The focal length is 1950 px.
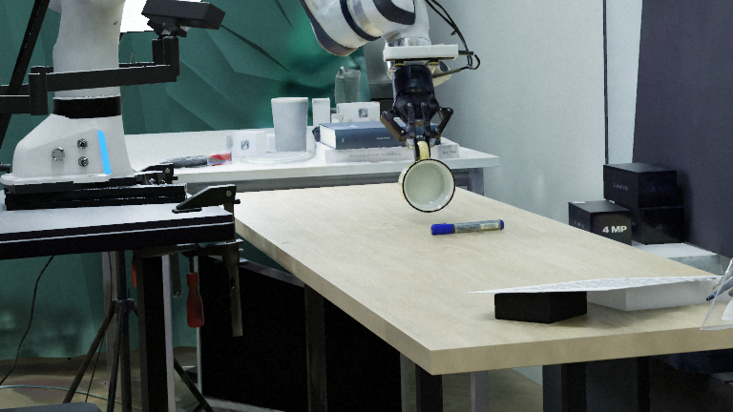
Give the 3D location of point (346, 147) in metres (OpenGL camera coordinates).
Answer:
(-0.043, 0.130, -4.310)

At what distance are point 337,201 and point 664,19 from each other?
2.954 ft

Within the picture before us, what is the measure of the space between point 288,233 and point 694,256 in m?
0.935

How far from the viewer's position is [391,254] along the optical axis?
3.099 m

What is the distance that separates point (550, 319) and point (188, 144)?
2.666m

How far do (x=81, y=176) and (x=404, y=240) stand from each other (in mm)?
549

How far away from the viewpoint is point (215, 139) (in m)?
5.090

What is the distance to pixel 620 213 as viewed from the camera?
13.354 ft

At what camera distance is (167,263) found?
4.224 m

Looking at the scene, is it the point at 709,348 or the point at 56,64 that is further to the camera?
the point at 56,64

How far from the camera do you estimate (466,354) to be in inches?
89.66

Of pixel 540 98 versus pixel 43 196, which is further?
pixel 540 98

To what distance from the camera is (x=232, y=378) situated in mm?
5138

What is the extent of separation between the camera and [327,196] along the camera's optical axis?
3.999 metres

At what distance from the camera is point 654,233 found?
4092mm

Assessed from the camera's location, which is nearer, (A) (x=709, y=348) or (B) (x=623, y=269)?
(A) (x=709, y=348)

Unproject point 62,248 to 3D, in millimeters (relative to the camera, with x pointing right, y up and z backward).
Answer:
(-462, -65, -2968)
